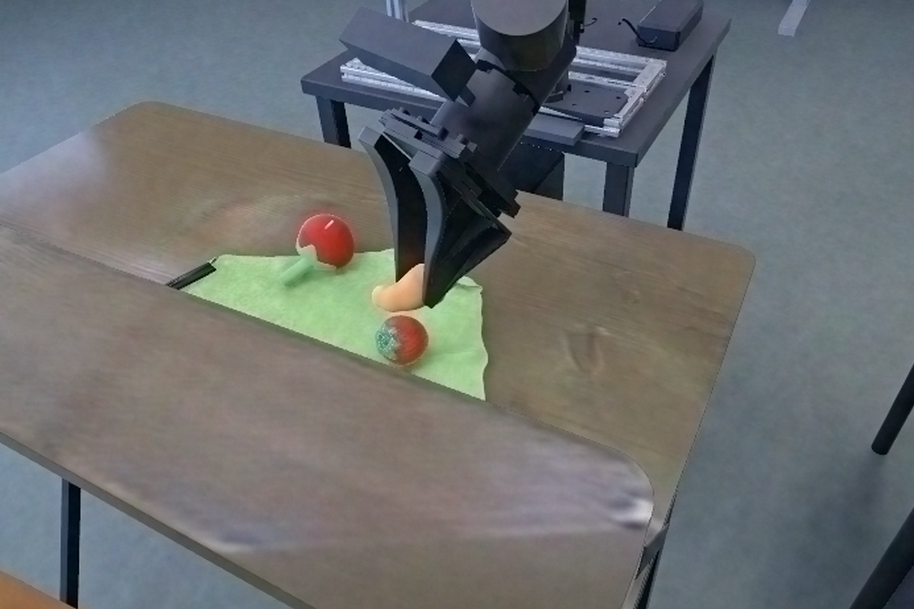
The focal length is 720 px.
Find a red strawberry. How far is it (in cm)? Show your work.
Position in the image: (408, 343)
Opposite edges: (380, 325), (423, 354)
Span in pixels = √((423 − 380)² + (354 − 325)²) = 52 px
Physical span ≈ 4.1 cm
Distance from the camera = focal length × physical span ÷ span in pixels = 720 × 4.1 ÷ 52 = 56.8 cm
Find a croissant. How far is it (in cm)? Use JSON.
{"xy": [412, 281], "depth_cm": 52.3}
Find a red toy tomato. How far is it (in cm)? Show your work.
Position in the image: (325, 237)
Opposite edges: (304, 224), (319, 269)
Span in pixels = √((319 − 304)² + (269 − 224)²) = 47 px
Physical span ≈ 4.3 cm
Distance from the camera = focal length × physical span ÷ span in pixels = 720 × 4.3 ÷ 47 = 65.9 cm
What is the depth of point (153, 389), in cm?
39.9
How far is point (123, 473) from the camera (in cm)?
35.7
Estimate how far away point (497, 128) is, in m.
0.48
